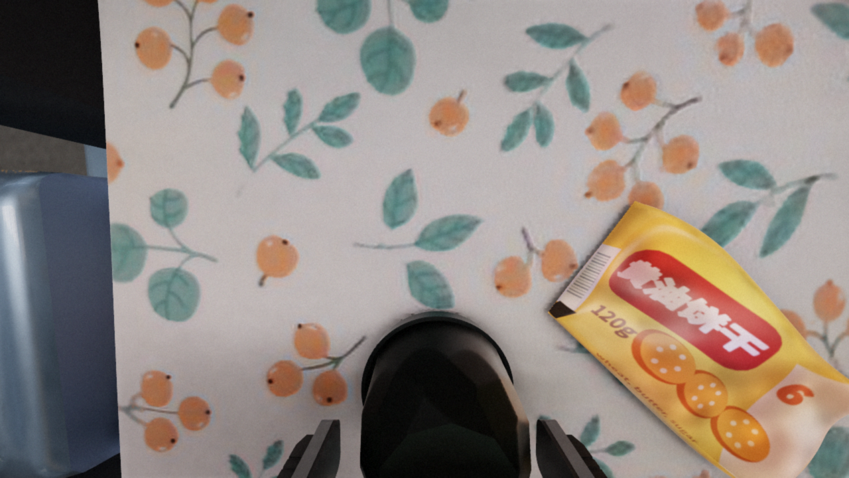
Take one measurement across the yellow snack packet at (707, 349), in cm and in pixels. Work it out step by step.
Physical size ≈ 15.3 cm
Opposite edges: (599, 246), (816, 452)
Apparent size = √((816 − 599)² + (452 − 246)²) = 299 px
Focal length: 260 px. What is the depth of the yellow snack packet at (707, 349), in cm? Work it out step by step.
Distance from the camera = focal length × physical size / apparent size = 260 × 15.3 / 299 = 13.3 cm
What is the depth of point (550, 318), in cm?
15.9
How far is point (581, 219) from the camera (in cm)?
15.5
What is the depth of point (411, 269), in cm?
15.7
